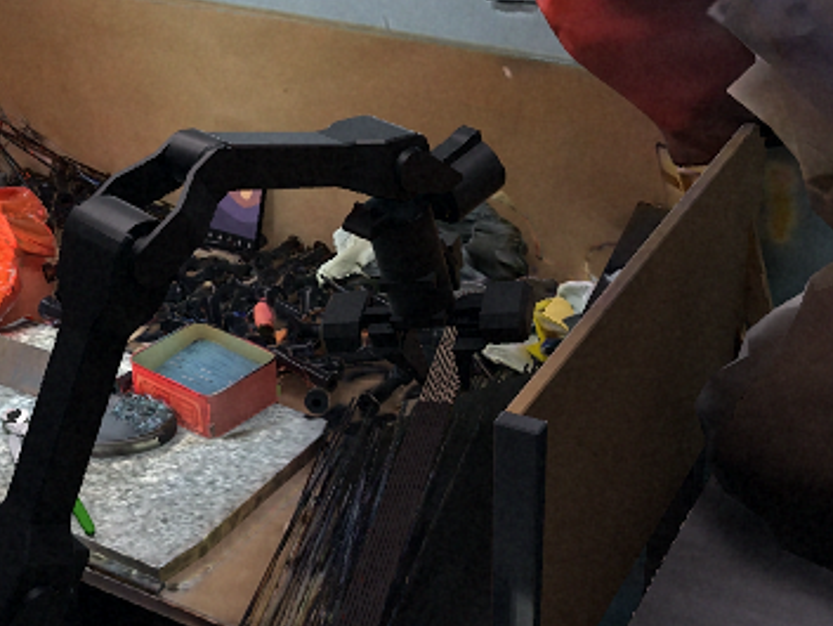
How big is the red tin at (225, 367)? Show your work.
Actual size ≈ 11.6 cm
Opposite edges: (164, 401), (264, 347)
Apparent size = sqrt((264 - 164)^2 + (401 - 347)^2) = 114 px
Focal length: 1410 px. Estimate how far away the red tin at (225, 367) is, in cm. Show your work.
Distance from the camera = focal length * actual size / apparent size = 1410 * 11.6 / 114 = 143.5 cm
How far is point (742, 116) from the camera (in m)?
1.287
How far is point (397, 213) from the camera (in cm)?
114.8
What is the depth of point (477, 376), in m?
1.448
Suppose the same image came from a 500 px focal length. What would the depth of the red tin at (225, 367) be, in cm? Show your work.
Distance from the camera = focal length * actual size / apparent size = 500 * 11.6 / 114 = 50.9 cm
